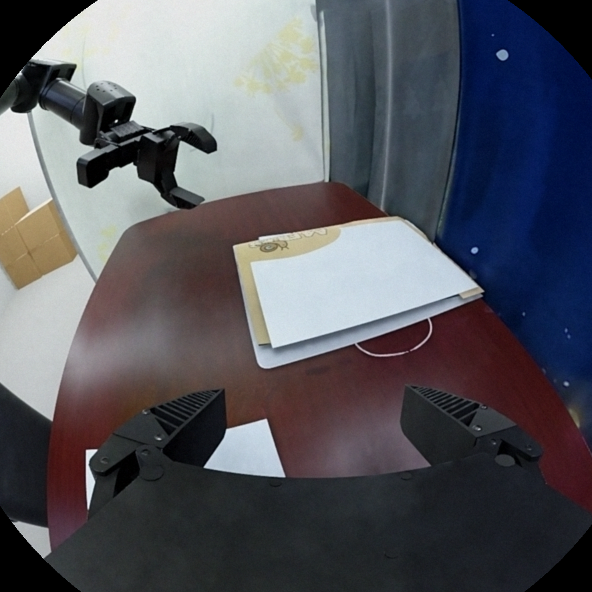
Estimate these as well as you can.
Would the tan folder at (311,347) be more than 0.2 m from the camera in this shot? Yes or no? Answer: yes
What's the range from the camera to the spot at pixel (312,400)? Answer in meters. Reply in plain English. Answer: It's roughly 0.212 m from the lens.
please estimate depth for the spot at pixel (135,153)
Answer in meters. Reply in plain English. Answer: I'd say 0.309 m.
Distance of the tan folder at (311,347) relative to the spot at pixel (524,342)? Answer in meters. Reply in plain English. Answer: They're about 0.278 m apart.
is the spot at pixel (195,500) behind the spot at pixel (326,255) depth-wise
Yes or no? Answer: no
